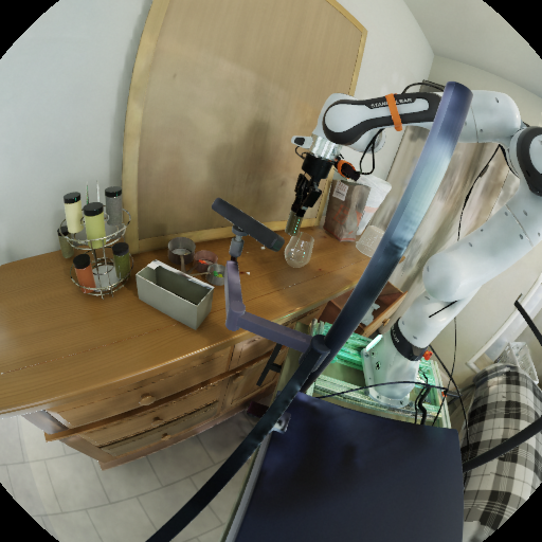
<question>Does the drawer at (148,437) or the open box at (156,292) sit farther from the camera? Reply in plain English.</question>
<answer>It would be the drawer.</answer>
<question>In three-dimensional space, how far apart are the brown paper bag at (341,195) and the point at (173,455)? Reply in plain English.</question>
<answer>They're about 148.3 centimetres apart.</answer>
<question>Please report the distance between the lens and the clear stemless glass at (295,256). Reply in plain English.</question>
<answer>Approximately 75.2 centimetres.</answer>
